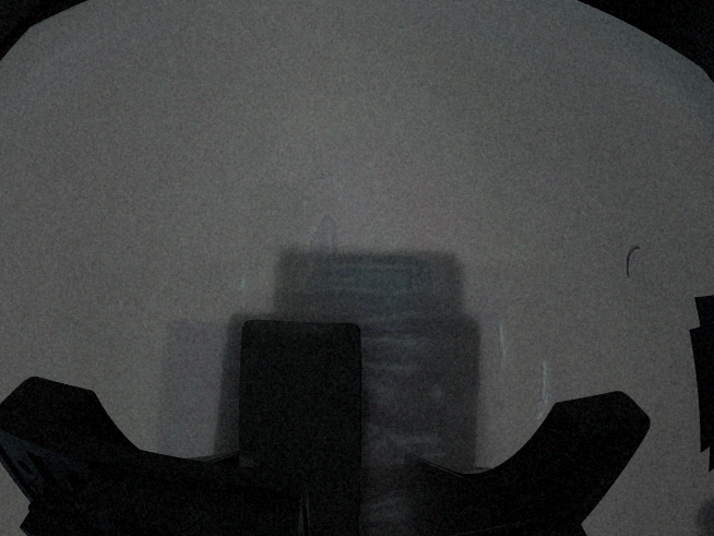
**How far does the camera sit from the spot at 211,501?
a. 3.2 cm b. 1.5 cm c. 0.4 cm d. 0.7 cm**
a.

**Which one is more distant from the lens: the spot at 518,253 or the spot at 201,20?
a. the spot at 518,253 b. the spot at 201,20**
b.

**Pick the farther one: the spot at 372,240 or the spot at 549,150.
a. the spot at 372,240 b. the spot at 549,150**
b.

**Less than 40 cm between the lens and the spot at 414,317?
a. Yes b. No**
a.

